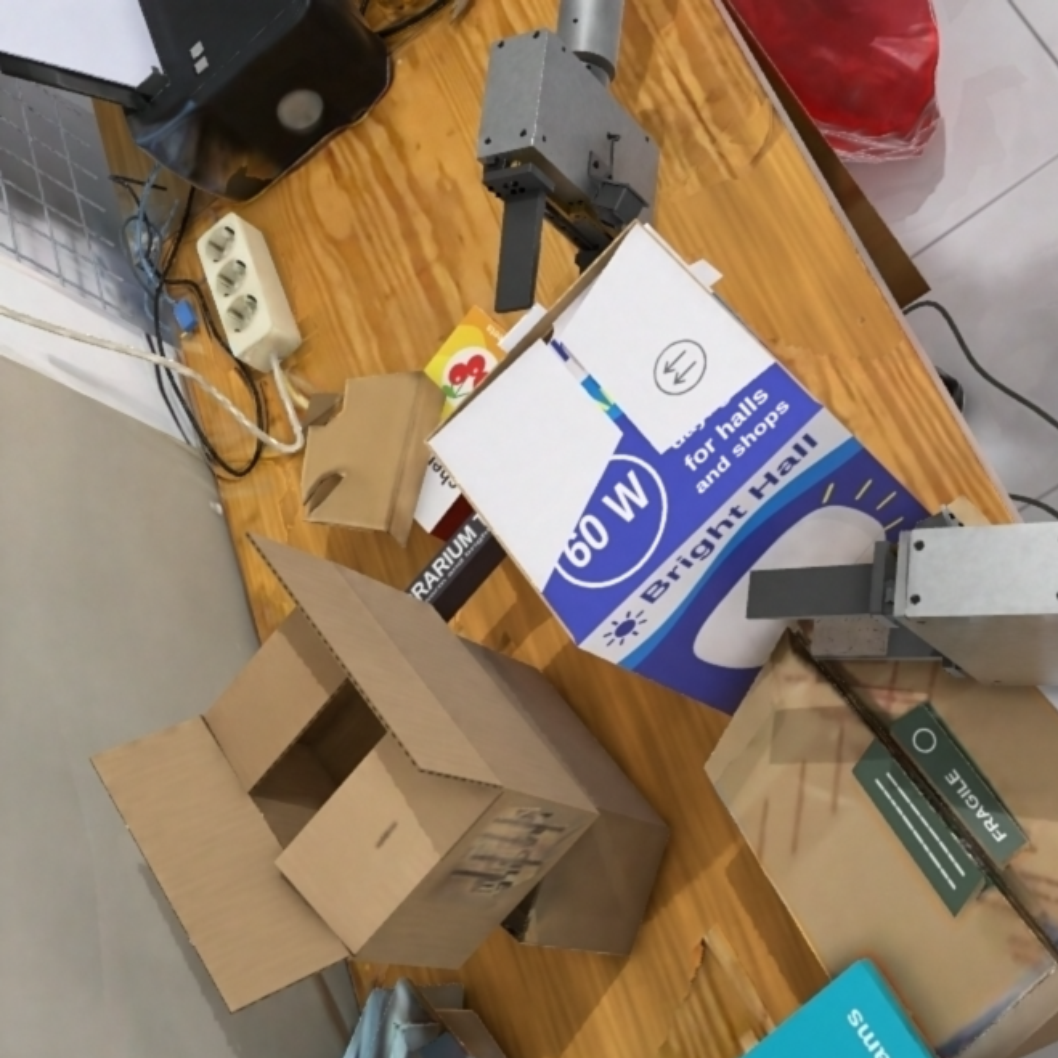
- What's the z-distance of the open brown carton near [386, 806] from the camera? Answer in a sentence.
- The open brown carton near [386, 806] appears at a camera distance of 0.82 meters.
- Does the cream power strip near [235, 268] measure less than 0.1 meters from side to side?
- yes
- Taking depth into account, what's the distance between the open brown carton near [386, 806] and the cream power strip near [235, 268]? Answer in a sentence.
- The real-world distance between the open brown carton near [386, 806] and the cream power strip near [235, 268] is approximately 0.73 meters.
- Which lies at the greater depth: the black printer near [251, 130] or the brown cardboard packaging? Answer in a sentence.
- Between the black printer near [251, 130] and the brown cardboard packaging, the one lying at greater depth is the black printer.
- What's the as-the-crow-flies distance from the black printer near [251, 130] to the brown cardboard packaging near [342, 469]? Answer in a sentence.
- The direct distance between the black printer near [251, 130] and the brown cardboard packaging near [342, 469] works out to 0.42 meters.
